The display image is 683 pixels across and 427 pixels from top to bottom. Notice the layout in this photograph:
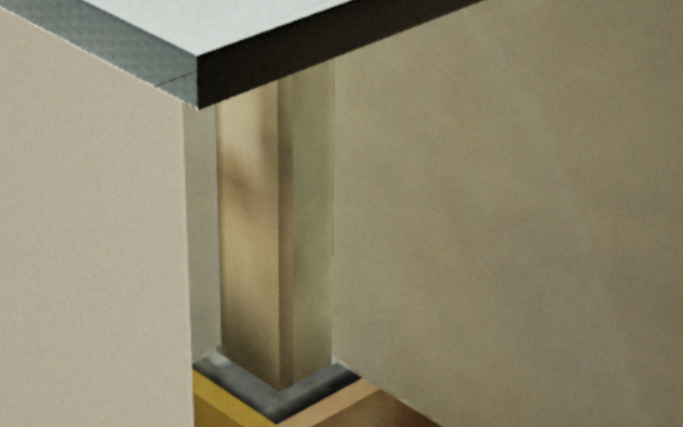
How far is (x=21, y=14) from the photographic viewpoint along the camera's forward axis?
0.994 meters

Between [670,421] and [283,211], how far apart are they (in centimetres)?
47.8

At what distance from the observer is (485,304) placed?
5.939 feet

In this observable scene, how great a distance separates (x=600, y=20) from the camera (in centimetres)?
156.2

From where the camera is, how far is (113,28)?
929 mm

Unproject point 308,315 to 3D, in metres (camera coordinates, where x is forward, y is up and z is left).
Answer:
(1.985, -0.115, 0.037)

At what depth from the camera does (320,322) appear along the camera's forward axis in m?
2.005

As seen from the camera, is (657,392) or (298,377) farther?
(298,377)

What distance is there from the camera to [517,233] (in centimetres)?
173.7

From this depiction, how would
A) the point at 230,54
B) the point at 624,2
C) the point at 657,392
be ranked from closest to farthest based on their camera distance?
the point at 230,54 < the point at 624,2 < the point at 657,392

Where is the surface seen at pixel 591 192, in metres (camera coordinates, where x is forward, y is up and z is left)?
(1.643, 0.020, -0.235)

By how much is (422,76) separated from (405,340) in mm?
325

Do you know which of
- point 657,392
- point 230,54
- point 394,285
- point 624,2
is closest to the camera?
point 230,54

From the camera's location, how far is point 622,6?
5.046ft

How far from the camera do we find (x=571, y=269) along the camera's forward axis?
1.699 metres

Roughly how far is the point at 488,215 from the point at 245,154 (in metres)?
0.292

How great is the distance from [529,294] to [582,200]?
0.465ft

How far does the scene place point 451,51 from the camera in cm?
171.9

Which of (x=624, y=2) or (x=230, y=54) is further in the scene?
(x=624, y=2)

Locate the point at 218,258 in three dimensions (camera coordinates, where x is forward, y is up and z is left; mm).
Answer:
(1999, -52, 141)

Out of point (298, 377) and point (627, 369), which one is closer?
point (627, 369)

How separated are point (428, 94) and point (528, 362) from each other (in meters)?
0.292

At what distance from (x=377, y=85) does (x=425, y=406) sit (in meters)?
0.373
